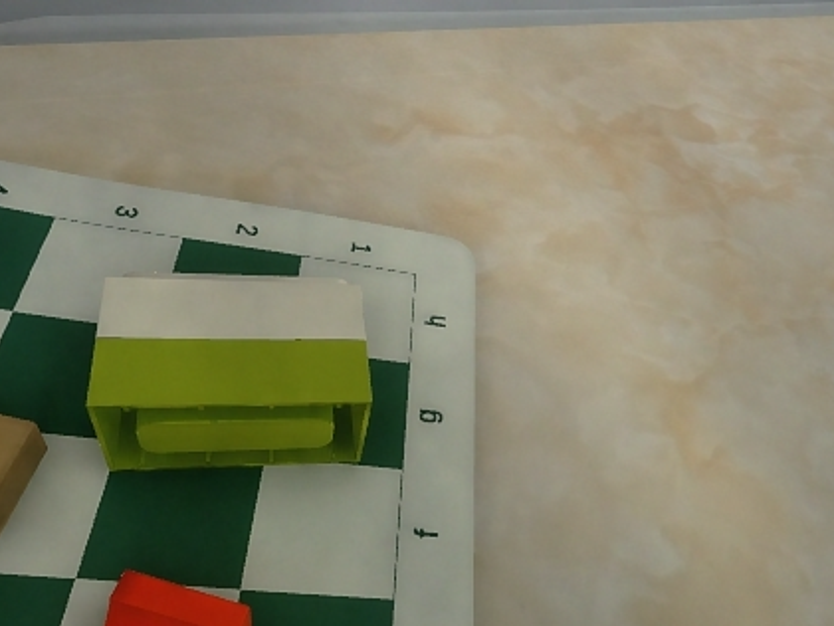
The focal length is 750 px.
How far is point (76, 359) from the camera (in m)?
0.208
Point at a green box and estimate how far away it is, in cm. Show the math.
Position in the image: (242, 415)
Edge pixels: (87, 405), (369, 405)
Span in the image = 369 − 87 = 282 px
Actual span ≈ 6.5 cm
Depth = focal length × actual span / span in the image = 750 × 6.5 / 282 = 17.3 cm
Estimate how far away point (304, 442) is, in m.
0.197
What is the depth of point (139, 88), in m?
0.277
